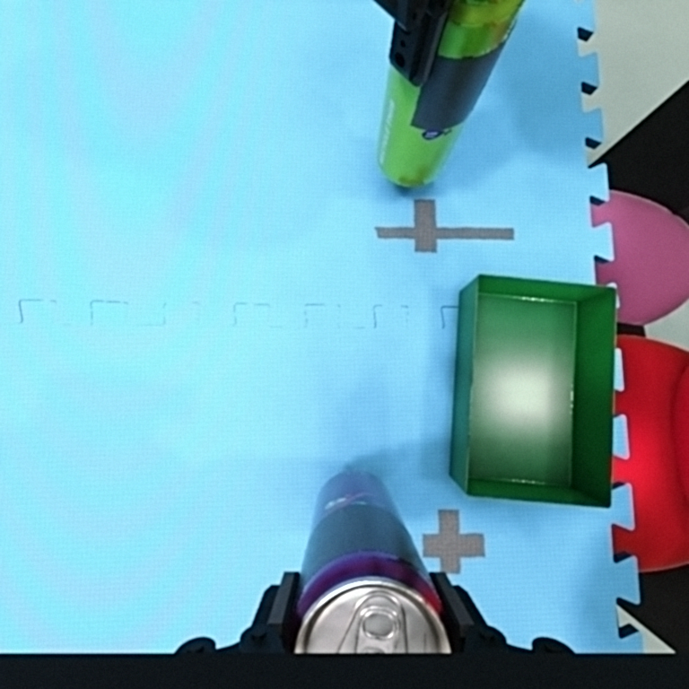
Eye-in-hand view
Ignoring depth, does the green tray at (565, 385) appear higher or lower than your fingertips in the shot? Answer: In the shot, the green tray at (565, 385) appears higher than the fingertips.
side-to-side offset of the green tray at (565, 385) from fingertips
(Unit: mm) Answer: Close to 179 millimetres right.
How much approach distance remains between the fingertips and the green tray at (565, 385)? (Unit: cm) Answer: The green tray at (565, 385): 13.6 centimetres.
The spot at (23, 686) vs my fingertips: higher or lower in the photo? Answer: The spot at (23, 686) is lower in the photo.
